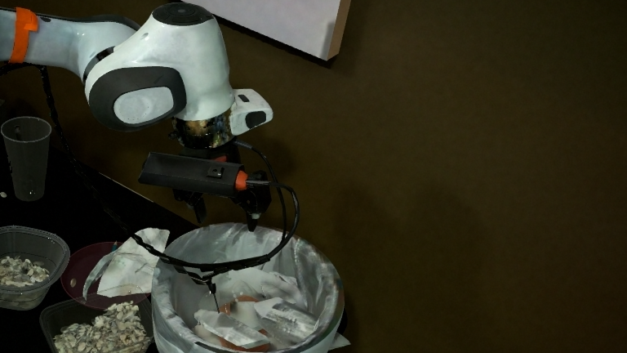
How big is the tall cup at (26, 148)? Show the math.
Real size: about 18.1 cm
Edge pixels: (26, 117), (26, 200)
Apparent size = 200 - 117 = 83 px
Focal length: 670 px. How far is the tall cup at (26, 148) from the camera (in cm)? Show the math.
Distance = focal length * real size / apparent size = 670 * 18.1 / 83 = 146.1 cm
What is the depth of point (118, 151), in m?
1.531
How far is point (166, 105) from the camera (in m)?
0.800
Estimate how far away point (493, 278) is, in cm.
118.4
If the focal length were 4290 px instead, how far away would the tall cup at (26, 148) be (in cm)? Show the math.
Distance = focal length * real size / apparent size = 4290 * 18.1 / 83 = 935.5 cm
